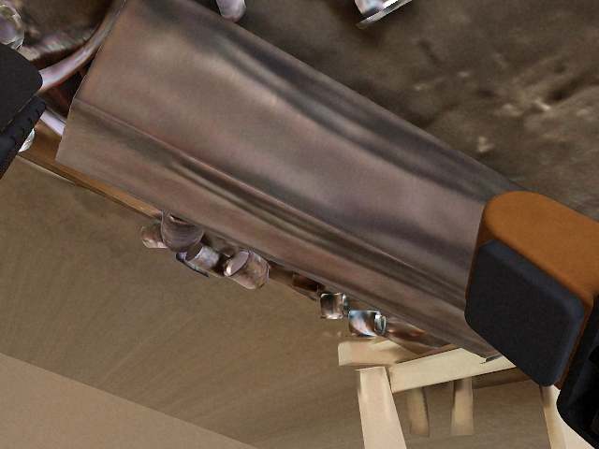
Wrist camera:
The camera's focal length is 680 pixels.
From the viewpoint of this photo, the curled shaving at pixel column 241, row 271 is 373 mm away.
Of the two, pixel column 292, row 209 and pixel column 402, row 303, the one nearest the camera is pixel column 292, row 209.
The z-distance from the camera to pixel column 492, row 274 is 120 mm.
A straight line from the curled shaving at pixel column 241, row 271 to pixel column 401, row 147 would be 145 mm long.
